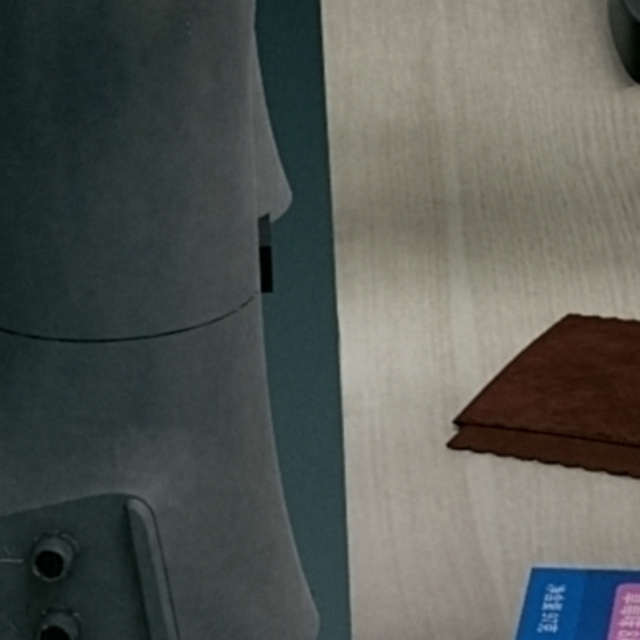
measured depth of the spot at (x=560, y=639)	1.55 m
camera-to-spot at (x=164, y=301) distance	1.54 m
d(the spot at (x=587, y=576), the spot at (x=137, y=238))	0.22 m
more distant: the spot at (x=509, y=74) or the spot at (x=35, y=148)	the spot at (x=509, y=74)
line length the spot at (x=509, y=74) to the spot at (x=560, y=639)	0.82 m
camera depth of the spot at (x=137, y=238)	1.53 m
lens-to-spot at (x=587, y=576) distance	1.60 m
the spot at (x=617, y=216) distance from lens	2.11 m
